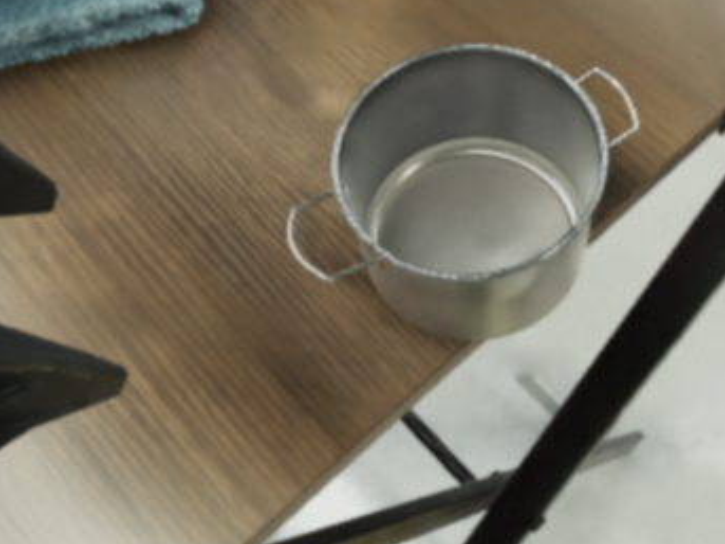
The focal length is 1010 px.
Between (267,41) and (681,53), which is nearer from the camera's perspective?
(681,53)

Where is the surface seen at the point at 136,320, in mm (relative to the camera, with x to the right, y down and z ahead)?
(-91, 20, 412)

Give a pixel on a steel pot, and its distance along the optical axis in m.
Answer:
[413,168], 0.422 m

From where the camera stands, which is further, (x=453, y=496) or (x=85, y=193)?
(x=453, y=496)

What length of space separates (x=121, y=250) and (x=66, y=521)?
0.112m

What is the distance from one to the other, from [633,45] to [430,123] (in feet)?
0.340

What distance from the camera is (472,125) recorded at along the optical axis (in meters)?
0.411

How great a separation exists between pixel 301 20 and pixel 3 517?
24.8cm

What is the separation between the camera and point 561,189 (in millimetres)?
409

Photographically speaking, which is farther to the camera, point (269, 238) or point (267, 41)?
point (267, 41)

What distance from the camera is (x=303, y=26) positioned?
0.464m

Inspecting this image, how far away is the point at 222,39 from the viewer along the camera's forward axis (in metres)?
0.467

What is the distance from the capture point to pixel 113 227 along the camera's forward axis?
17.01 inches

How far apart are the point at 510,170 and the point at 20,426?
22.3cm

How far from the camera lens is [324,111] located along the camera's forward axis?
0.443 m

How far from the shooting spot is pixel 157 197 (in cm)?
43.5

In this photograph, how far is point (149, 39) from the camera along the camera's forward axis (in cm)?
47.2

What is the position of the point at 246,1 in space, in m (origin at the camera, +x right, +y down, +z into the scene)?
(-0.054, -0.126, 0.474)
